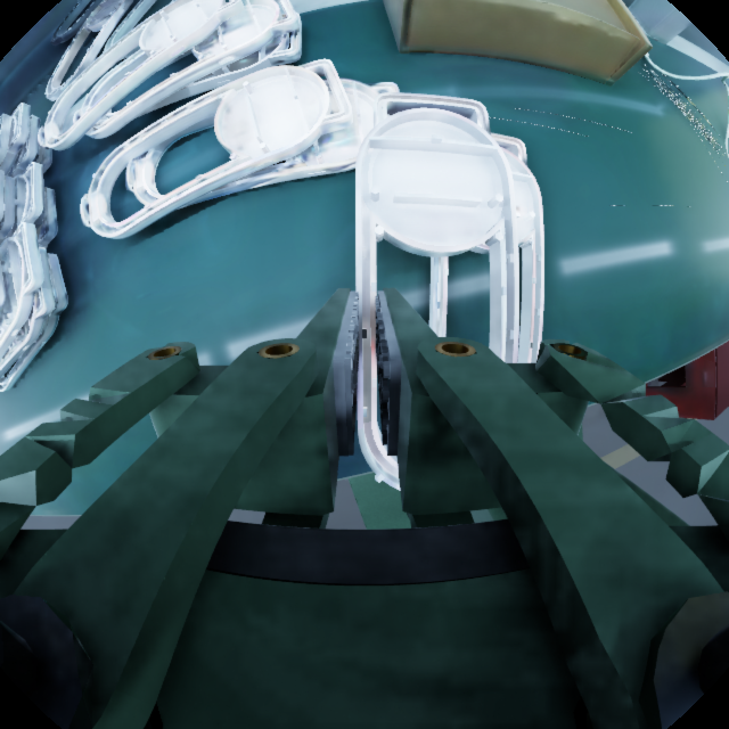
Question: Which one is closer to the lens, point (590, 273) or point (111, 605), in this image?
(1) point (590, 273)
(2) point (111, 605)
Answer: 2

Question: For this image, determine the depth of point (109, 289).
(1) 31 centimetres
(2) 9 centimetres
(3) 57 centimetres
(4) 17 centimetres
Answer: 4

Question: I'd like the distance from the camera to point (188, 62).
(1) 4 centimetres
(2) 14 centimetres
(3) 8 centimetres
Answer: 2

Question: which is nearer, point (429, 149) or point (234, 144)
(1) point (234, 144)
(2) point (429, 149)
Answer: 2

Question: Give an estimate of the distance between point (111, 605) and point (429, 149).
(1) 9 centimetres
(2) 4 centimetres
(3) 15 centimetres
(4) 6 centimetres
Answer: 3

